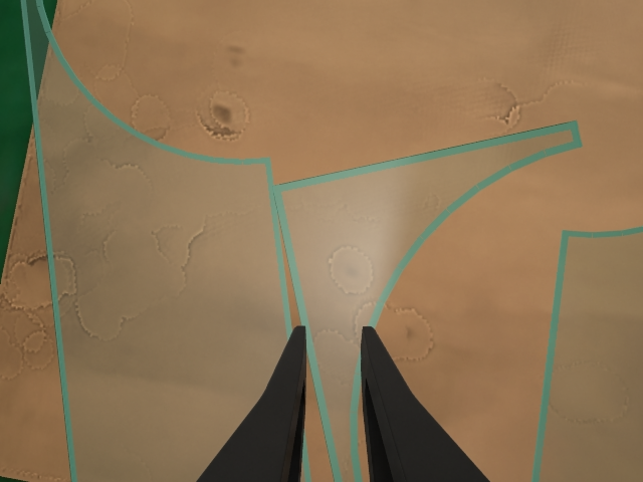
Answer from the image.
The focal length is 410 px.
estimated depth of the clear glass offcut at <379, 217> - 13.2 cm
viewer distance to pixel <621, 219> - 17.3 cm
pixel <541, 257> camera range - 17.3 cm
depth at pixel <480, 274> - 17.3 cm
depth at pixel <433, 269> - 17.4 cm
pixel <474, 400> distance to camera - 17.2 cm
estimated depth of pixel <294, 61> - 17.8 cm
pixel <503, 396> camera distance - 17.2 cm
